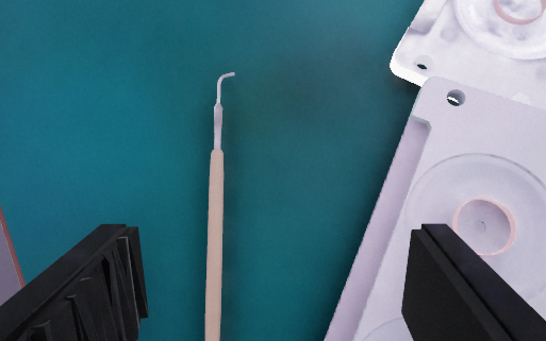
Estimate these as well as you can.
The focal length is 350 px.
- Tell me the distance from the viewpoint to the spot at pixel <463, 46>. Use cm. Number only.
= 14.3
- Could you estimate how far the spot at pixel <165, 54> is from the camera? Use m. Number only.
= 0.170
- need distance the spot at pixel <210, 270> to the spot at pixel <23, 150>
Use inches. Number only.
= 4.2
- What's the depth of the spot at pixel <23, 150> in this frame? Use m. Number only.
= 0.165
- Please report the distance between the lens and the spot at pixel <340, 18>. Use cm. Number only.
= 16.4
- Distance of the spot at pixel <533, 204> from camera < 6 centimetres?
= no
